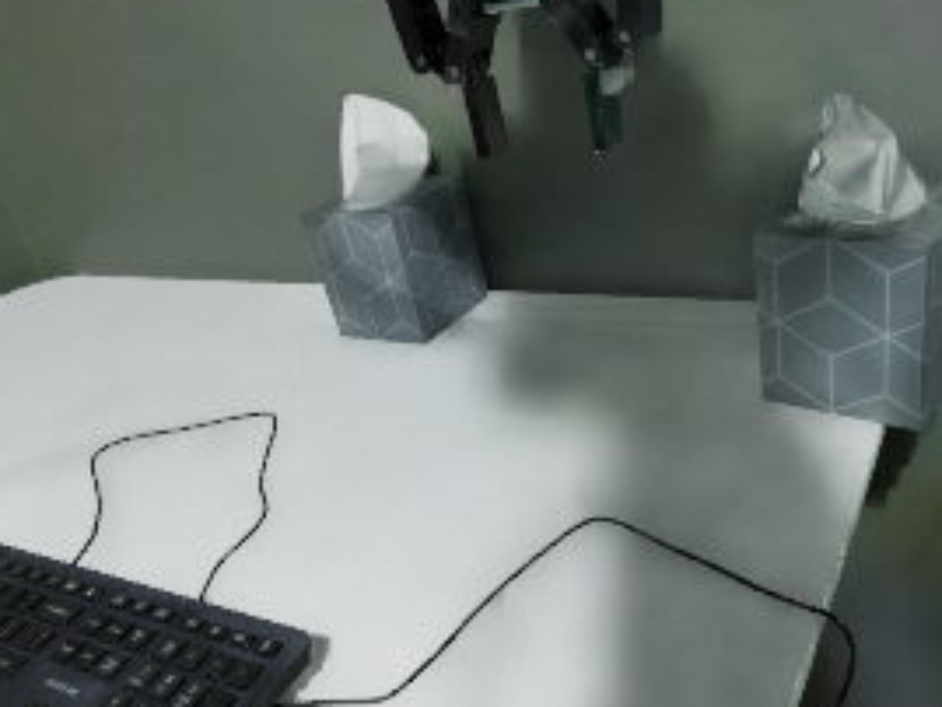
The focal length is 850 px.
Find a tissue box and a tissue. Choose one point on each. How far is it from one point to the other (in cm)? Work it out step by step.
Tissue box: pixel (824, 330), depth ≈ 57.0 cm
Tissue: pixel (852, 187), depth ≈ 51.7 cm
Offset in the image plane ≈ 8.2 cm
Depth offset = 57.0 − 51.7 = 5.3 cm
Straight-line distance = √(offset in the image plane² + depth offset²) = √(8.2² + 5.3²) = 9.8 cm
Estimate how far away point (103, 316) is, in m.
1.053
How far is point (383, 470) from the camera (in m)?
0.635
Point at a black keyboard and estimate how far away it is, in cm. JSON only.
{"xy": [57, 673], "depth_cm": 47.2}
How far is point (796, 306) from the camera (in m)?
0.573
